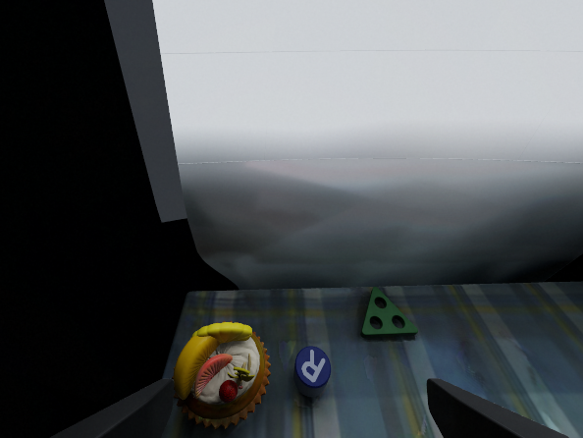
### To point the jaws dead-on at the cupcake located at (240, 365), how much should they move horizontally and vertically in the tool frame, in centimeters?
left 3.6 cm, down 3.8 cm

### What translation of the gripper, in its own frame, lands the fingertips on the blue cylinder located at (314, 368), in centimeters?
right 1.8 cm, down 5.1 cm, forward 11.3 cm

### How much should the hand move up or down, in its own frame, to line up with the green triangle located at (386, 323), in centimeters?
down 3.4 cm

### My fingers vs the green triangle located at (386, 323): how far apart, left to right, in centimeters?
right 9.3 cm

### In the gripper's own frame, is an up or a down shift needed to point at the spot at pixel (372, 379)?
down

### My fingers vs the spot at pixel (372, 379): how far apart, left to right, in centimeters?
right 7.0 cm

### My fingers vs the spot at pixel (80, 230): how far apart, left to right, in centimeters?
left 32.6 cm

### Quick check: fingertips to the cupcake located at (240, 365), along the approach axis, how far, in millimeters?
roughly 92 mm

